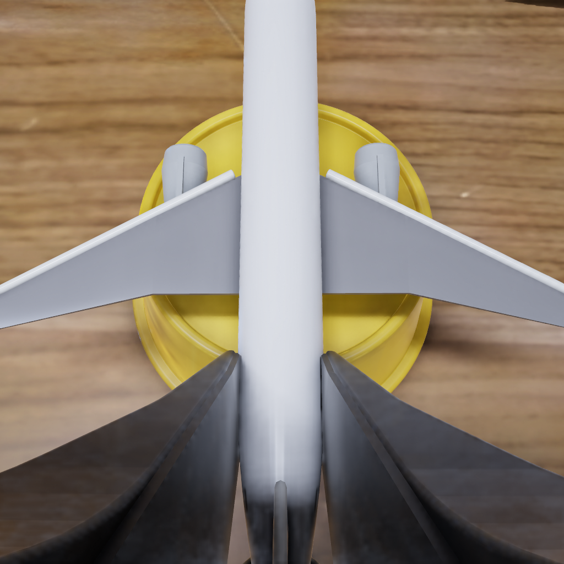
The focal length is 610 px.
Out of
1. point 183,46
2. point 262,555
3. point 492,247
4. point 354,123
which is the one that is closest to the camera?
point 262,555

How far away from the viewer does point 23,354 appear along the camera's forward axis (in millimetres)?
178

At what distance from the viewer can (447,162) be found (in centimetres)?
19.9

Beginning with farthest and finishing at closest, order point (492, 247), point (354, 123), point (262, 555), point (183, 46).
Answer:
1. point (183, 46)
2. point (492, 247)
3. point (354, 123)
4. point (262, 555)

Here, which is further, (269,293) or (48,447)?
(48,447)

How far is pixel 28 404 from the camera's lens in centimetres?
17.4

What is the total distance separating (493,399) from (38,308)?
127 mm

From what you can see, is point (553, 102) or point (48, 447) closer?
point (48, 447)

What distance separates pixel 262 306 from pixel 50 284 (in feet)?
0.136

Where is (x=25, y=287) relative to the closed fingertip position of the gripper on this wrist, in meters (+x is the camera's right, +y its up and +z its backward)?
(-0.047, 0.015, -0.002)

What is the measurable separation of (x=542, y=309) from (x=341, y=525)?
58 millimetres

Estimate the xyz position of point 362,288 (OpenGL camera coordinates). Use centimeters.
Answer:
(1.5, -0.1, -11.4)

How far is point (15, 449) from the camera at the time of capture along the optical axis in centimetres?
17.0

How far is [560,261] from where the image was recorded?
7.46 inches

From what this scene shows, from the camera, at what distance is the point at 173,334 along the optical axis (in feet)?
0.457

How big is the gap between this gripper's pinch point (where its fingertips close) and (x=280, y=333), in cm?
1.3

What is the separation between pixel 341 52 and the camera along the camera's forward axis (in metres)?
0.212

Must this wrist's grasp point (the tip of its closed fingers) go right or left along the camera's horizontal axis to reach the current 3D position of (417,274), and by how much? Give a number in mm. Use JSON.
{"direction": "right", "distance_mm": 26}

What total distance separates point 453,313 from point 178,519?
0.144 meters

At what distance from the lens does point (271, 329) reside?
10.2cm

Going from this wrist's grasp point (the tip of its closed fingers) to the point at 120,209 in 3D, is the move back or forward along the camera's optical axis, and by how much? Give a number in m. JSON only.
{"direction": "forward", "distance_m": 0.080}

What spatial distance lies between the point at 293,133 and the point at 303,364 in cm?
4.3

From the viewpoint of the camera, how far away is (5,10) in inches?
8.46

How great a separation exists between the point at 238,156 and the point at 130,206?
5.7cm

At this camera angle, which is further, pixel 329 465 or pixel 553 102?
pixel 553 102

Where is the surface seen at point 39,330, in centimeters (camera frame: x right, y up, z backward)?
(-7.1, -1.4, -18.0)

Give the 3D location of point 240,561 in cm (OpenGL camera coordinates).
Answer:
(-1.1, -7.4, -16.2)
